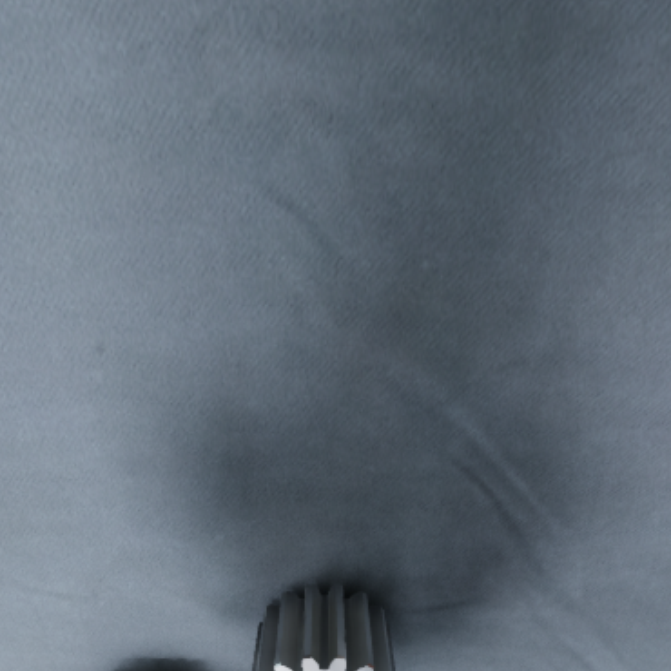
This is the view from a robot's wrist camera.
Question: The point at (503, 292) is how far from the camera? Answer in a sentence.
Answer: It's 11.0 cm away.

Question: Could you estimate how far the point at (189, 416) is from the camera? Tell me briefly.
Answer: Depth: 11.7 cm.

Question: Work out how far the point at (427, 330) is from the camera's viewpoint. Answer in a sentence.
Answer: I'd estimate 11.2 cm.

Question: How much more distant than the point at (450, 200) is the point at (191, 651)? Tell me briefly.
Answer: Just about 3.8 cm.

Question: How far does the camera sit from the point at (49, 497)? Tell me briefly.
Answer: Around 12.4 cm.

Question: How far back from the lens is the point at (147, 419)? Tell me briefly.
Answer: 11.8 cm or so.

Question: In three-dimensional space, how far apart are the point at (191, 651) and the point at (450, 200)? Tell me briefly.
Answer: About 15.5 cm.

